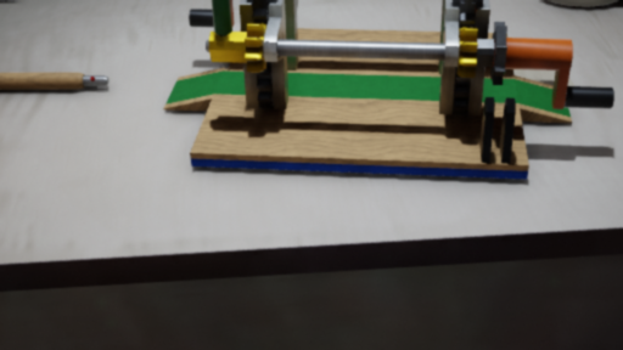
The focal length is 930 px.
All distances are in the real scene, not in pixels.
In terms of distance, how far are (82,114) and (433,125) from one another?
235 mm

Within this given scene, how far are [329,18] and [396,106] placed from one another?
17.4 centimetres

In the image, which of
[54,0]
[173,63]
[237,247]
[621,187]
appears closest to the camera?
[237,247]

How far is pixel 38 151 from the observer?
586mm

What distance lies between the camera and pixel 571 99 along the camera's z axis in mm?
548

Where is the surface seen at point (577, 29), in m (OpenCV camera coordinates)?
(0.206, -0.113, 0.718)

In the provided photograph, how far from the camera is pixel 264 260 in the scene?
0.501m

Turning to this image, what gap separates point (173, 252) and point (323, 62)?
0.703 feet

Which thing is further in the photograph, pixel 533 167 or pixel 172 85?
pixel 172 85

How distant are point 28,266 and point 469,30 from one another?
278 millimetres

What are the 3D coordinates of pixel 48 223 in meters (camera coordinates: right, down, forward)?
(-0.148, 0.027, 0.521)

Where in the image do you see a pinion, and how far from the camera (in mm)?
(253,54), 545 mm

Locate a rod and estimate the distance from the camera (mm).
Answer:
[12, 78], 647 mm

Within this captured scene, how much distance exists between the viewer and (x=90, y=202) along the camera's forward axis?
537mm

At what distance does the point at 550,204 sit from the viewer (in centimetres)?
52.4

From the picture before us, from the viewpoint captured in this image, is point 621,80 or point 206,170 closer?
point 206,170

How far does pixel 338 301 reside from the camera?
525mm

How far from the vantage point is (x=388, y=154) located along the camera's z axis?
1.801ft

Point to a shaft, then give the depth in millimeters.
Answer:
[327, 45], 548 millimeters

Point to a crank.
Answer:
(517, 50)

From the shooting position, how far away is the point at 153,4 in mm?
780
